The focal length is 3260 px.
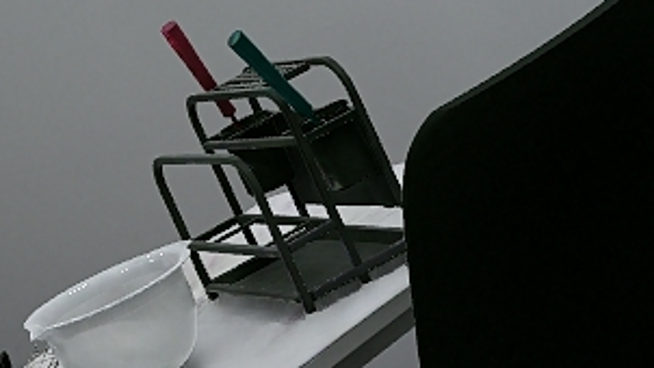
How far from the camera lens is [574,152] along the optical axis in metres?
2.944

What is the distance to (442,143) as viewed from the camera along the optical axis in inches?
110.61

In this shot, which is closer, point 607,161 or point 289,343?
point 607,161

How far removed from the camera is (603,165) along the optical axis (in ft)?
9.797

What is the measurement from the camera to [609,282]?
3047 millimetres

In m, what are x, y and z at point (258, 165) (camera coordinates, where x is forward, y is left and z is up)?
(4.167, 0.087, 0.024)

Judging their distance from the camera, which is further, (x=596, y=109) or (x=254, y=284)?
(x=254, y=284)

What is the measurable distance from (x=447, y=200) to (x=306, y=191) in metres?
1.404

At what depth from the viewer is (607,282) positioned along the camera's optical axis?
3044mm

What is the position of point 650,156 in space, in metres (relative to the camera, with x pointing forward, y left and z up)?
(3.052, -0.302, 0.025)

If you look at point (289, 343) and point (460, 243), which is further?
point (289, 343)

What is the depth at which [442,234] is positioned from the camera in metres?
2.835

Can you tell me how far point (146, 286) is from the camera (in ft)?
12.486

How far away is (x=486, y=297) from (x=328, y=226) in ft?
3.363

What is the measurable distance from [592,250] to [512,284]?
0.395 ft

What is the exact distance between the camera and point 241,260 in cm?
437.6

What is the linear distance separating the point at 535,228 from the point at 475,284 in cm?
8.5

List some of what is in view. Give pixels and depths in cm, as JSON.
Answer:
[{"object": "white mixing bowl", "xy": [118, 343], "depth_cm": 382.0}, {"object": "dark green utensil rack", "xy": [362, 250], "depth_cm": 407.8}]
